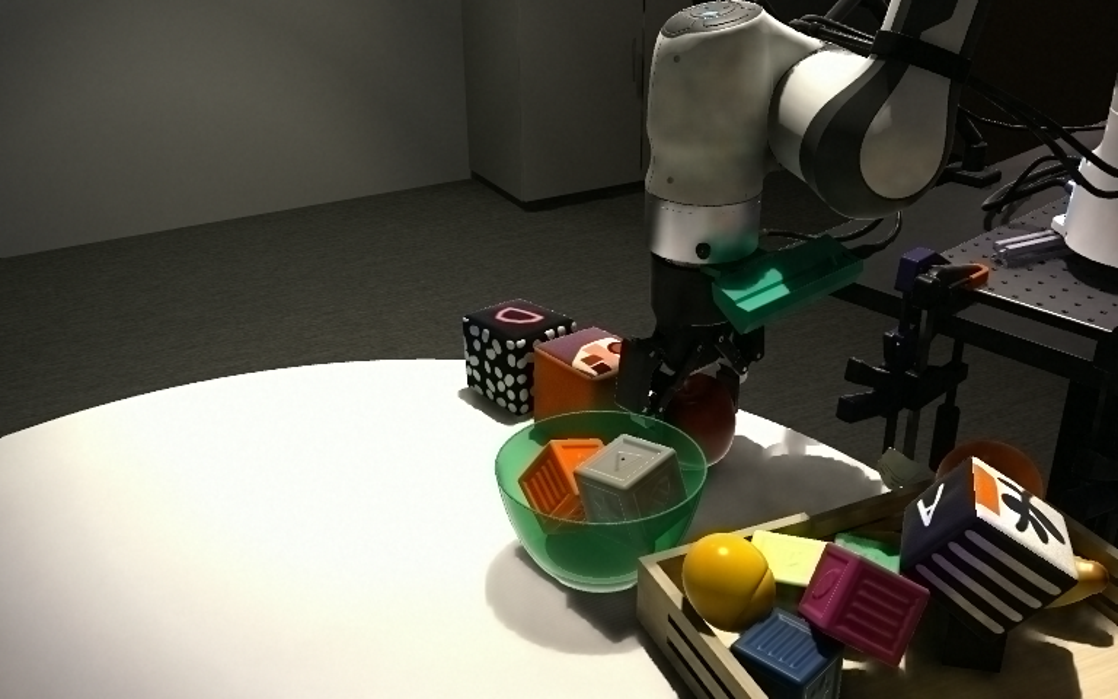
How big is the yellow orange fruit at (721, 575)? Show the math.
Actual size: about 6.1 cm
Opposite edges: (692, 546), (763, 617)
Apparent size = sqrt((763 - 692)^2 + (617 - 546)^2) = 100 px
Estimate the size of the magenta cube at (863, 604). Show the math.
Actual size: about 6.9 cm
Opposite edges: (810, 578), (913, 629)
Apparent size = sqrt((913 - 810)^2 + (629 - 578)^2) = 115 px
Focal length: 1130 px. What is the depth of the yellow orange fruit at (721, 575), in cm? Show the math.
Depth = focal length * actual size / apparent size = 1130 * 6.1 / 100 = 68.9 cm
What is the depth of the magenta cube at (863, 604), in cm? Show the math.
Depth = focal length * actual size / apparent size = 1130 * 6.9 / 115 = 67.8 cm
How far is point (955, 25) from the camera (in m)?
0.733
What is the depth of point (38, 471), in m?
0.969
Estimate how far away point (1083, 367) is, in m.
1.024
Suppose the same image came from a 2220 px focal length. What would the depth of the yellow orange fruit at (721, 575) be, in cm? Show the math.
Depth = focal length * actual size / apparent size = 2220 * 6.1 / 100 = 135.4 cm
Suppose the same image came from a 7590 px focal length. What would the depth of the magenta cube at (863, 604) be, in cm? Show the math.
Depth = focal length * actual size / apparent size = 7590 * 6.9 / 115 = 455.4 cm
